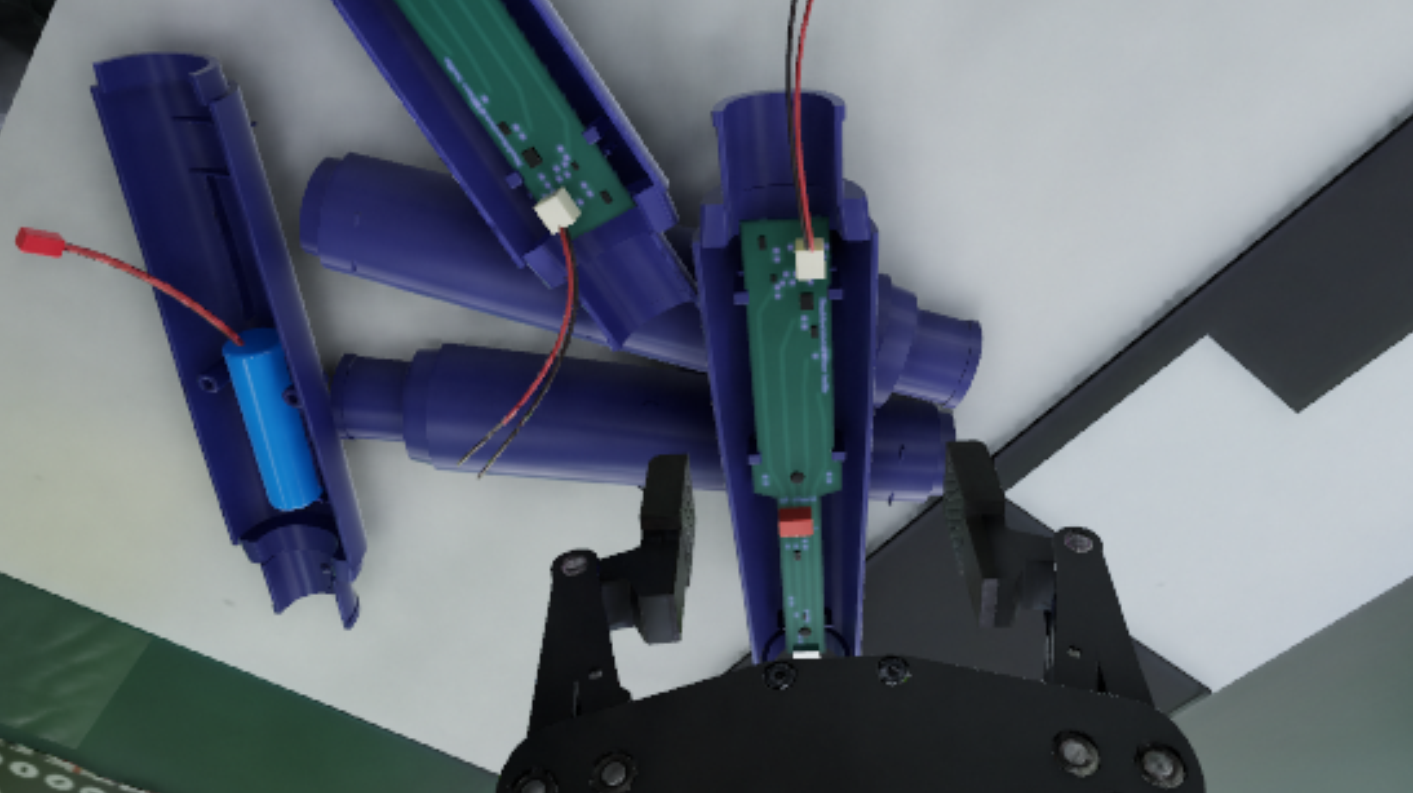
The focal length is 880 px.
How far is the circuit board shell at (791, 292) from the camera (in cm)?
18.8
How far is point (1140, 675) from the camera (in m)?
0.128
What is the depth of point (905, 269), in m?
0.227
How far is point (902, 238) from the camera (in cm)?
22.2
